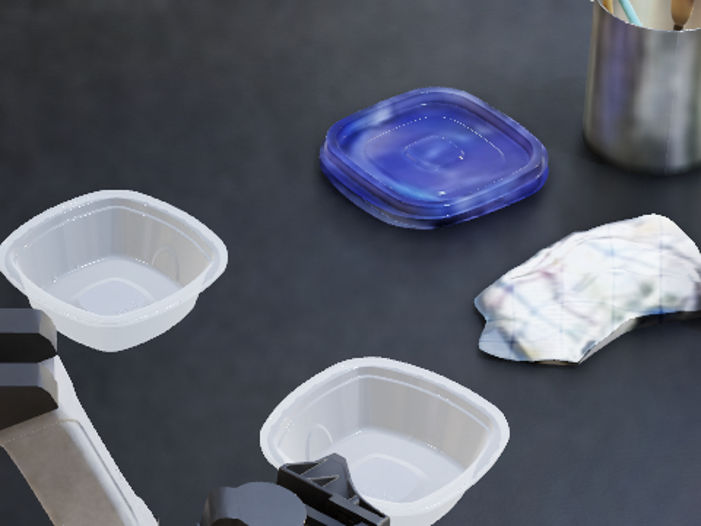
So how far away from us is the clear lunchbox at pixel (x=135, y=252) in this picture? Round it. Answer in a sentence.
The distance from the camera to the clear lunchbox at pixel (x=135, y=252) comes out to 2.8 m.
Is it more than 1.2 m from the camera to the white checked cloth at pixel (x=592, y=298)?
yes
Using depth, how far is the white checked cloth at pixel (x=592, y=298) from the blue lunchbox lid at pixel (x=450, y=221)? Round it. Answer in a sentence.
Taking depth into account, the white checked cloth at pixel (x=592, y=298) and the blue lunchbox lid at pixel (x=450, y=221) are 0.2 m apart.
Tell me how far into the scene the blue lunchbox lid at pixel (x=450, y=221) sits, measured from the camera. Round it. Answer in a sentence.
As far as I can tell, the blue lunchbox lid at pixel (x=450, y=221) is 2.9 m from the camera.
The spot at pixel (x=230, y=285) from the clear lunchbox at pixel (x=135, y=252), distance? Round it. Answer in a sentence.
A string stretched from the spot at pixel (x=230, y=285) to the clear lunchbox at pixel (x=135, y=252) would measure 0.1 m.
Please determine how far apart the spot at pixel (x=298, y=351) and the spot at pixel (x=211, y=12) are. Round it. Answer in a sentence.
A string stretched from the spot at pixel (x=298, y=351) to the spot at pixel (x=211, y=12) would measure 0.6 m.
